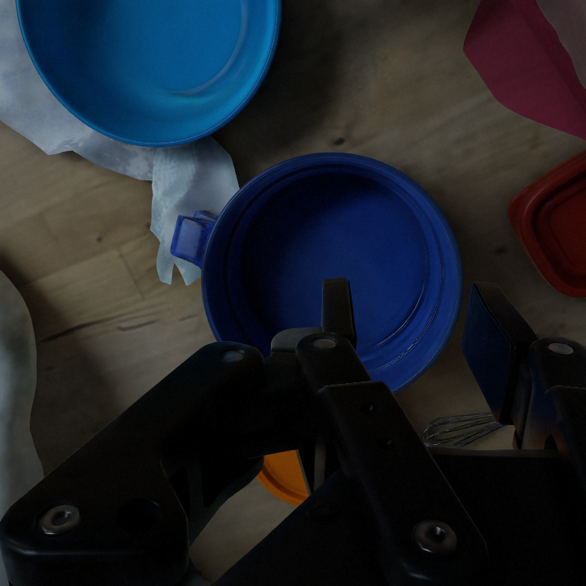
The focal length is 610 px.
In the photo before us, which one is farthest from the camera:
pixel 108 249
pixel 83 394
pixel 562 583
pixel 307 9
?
pixel 83 394

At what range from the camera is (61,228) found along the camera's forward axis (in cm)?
34.2

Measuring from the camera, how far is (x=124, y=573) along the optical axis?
76 mm

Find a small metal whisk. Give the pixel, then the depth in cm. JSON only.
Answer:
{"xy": [424, 433], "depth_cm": 34.9}

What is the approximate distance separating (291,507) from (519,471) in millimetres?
312

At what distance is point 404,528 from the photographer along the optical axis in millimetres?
74

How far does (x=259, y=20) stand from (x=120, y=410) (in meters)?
0.237

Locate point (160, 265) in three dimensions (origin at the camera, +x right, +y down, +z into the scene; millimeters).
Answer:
(-66, -14, 307)

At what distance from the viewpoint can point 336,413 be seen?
0.096m

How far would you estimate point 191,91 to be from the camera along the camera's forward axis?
30.3cm

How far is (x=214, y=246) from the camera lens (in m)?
0.257

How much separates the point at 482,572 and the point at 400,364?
0.206 metres

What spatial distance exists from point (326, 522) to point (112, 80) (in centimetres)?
27.5

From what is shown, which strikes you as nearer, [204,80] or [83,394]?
[204,80]

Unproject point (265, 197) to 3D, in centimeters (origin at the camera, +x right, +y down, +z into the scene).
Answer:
(-1.2, -4.4, 28.2)

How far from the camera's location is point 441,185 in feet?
1.020

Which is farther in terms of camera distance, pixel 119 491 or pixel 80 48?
pixel 80 48

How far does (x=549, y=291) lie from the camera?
0.322 meters
